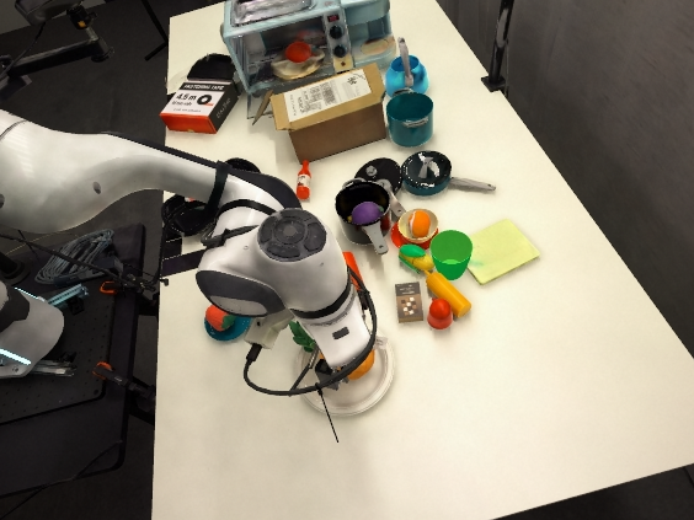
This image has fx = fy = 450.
Query: Find the distance between the pale yellow-green slab at (513, 251) and the teal cooking pot at (418, 122). Use inches. Digits only.
Result: 14.5
Query: The green plastic cup at (444, 245) further away than the brown cardboard box at (326, 128)?
Result: Nope
Query: What depth would a depth sensor at the camera report for the spot at (122, 384) in inches? Digits only.
Result: 34.7
